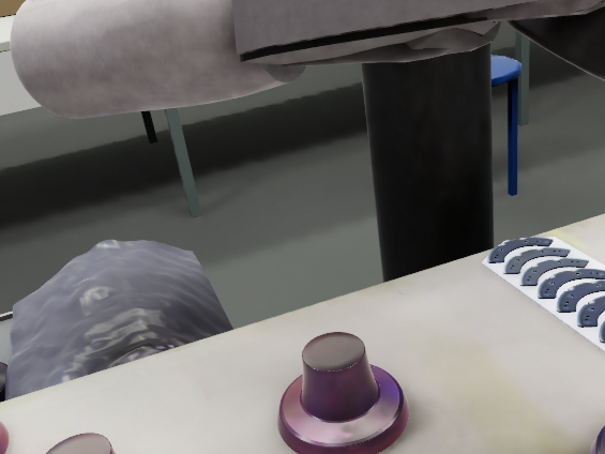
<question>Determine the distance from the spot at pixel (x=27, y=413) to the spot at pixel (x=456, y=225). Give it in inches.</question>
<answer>17.3 inches</answer>
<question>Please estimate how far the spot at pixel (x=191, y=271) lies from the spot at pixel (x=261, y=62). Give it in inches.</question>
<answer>15.8 inches</answer>
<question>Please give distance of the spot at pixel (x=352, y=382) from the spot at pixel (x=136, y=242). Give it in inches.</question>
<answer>17.9 inches</answer>
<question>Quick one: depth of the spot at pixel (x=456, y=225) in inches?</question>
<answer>27.2 inches</answer>
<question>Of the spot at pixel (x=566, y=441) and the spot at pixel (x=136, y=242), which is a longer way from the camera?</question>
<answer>The spot at pixel (x=136, y=242)</answer>
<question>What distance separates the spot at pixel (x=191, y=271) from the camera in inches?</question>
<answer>28.1 inches</answer>
